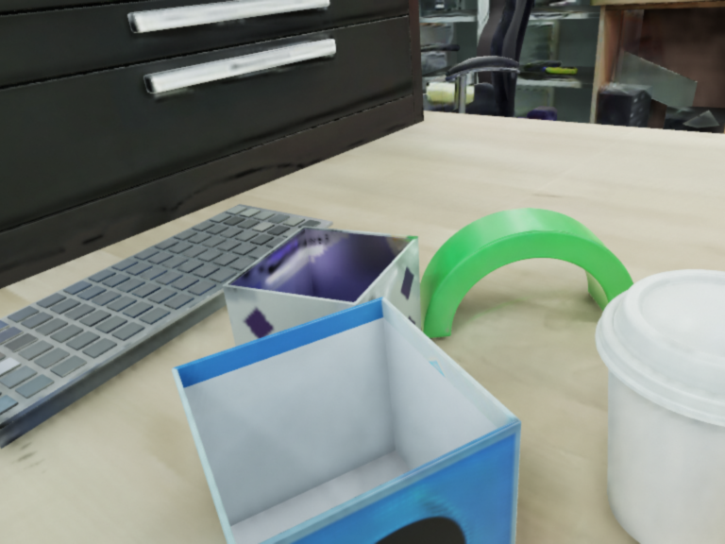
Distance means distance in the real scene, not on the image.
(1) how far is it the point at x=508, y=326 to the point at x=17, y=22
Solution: 17.6 inches
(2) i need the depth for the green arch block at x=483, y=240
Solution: 13.6 inches
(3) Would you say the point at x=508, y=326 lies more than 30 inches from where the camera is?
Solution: no
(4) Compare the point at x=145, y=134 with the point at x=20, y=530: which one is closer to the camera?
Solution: the point at x=20, y=530
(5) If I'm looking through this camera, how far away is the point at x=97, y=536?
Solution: 10.3 inches
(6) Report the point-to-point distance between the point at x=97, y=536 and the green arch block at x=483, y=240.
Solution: 10.0 inches
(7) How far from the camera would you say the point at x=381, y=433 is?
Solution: 10.9 inches
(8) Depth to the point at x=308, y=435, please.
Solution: 10.0 inches
